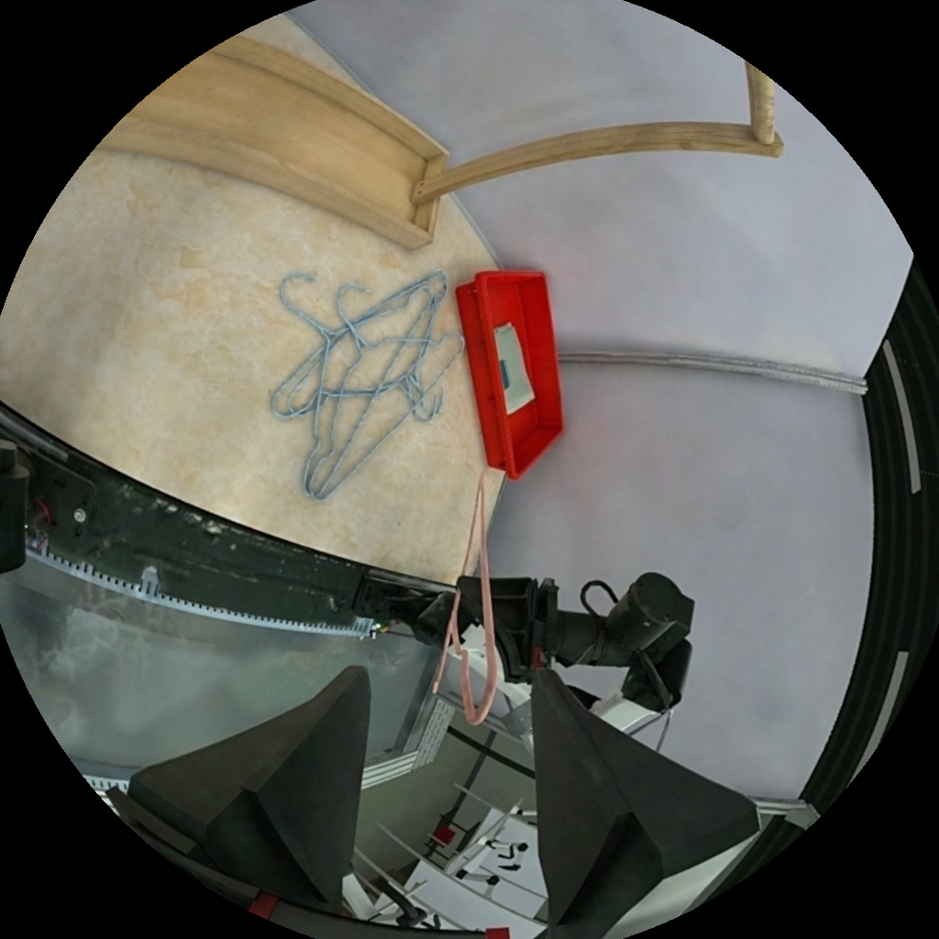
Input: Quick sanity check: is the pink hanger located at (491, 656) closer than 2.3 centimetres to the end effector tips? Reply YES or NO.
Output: NO.
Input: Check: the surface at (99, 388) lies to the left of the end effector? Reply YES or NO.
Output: YES.
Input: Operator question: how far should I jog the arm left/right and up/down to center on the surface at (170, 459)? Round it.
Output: The offset is 33 centimetres to the left and 11 centimetres up.
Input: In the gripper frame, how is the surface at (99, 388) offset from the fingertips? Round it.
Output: In the end effector's own frame, reaching the surface at (99, 388) takes a move of 38 centimetres to the left, 17 centimetres up and 8 centimetres forward.
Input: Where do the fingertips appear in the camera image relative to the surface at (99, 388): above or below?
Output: In the camera image, the fingertips are below the surface at (99, 388).
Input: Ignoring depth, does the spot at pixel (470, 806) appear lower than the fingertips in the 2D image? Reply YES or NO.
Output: YES.
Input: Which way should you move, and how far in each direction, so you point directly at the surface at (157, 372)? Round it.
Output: The offset is 33 centimetres to the left and 20 centimetres up.
